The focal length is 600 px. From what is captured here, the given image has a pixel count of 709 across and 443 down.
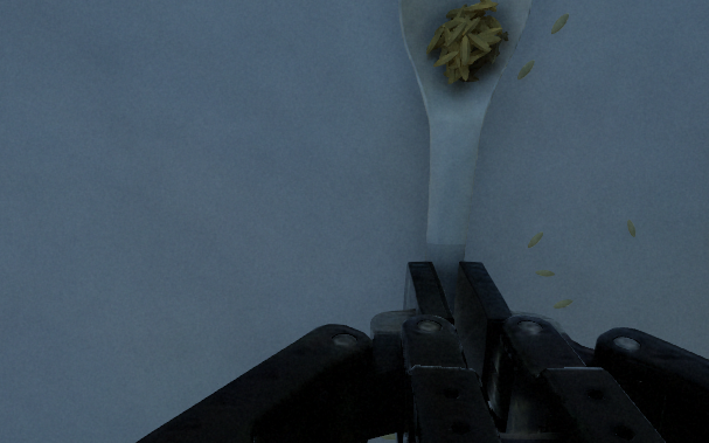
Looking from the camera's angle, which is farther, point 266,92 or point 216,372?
point 216,372

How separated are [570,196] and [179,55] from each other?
150 millimetres

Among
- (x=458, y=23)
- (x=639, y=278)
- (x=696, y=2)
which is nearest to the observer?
(x=458, y=23)

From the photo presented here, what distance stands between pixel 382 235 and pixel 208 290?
6.9 cm

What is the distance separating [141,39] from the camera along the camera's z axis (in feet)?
0.672

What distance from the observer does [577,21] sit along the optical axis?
20.8 centimetres

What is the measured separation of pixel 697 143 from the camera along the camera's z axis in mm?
218

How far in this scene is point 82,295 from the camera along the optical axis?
0.224 metres

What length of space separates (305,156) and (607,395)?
0.464ft

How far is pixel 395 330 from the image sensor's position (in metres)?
0.136

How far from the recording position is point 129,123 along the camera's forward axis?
211 mm

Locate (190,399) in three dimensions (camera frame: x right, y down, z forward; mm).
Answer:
(-64, 70, 234)

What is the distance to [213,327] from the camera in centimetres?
22.8

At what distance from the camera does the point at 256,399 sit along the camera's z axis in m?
0.101

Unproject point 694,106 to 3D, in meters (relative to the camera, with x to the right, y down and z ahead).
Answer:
(0.122, -0.041, 0.215)

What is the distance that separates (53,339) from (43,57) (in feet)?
0.342

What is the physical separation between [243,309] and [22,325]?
8.4cm

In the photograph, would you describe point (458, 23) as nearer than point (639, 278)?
Yes

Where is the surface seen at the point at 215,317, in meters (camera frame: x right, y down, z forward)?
(-0.053, 0.037, 0.227)

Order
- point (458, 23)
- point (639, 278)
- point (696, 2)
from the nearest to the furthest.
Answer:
point (458, 23)
point (696, 2)
point (639, 278)

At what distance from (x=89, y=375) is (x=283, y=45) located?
0.146 meters

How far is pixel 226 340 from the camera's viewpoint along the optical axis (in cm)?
22.9
